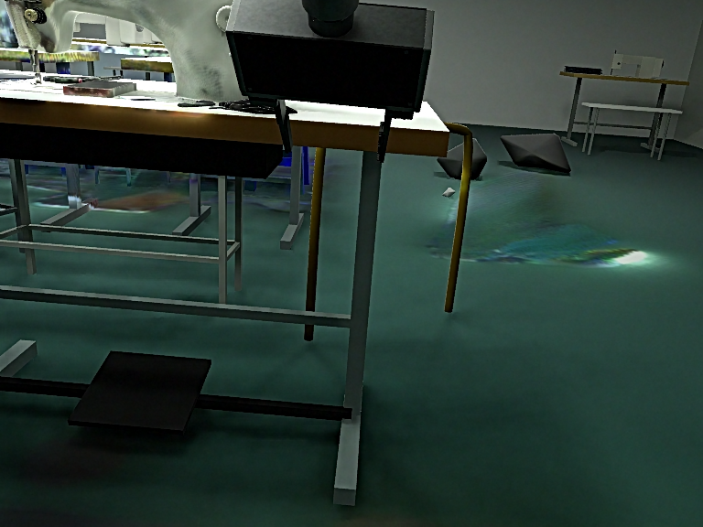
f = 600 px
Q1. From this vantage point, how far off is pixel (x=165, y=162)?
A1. That's 107.3cm.

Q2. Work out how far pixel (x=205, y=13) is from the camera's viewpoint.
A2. 103.0cm from the camera.

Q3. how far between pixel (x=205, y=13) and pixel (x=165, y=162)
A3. About 26.4cm.

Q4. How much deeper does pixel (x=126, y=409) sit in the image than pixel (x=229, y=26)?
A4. 91.4cm more distance.

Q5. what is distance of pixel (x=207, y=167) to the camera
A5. Somewhere near 107.2cm.

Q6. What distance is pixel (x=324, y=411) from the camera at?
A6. It's 143.2cm away.

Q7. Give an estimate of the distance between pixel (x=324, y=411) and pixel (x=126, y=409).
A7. I get 45.4cm.

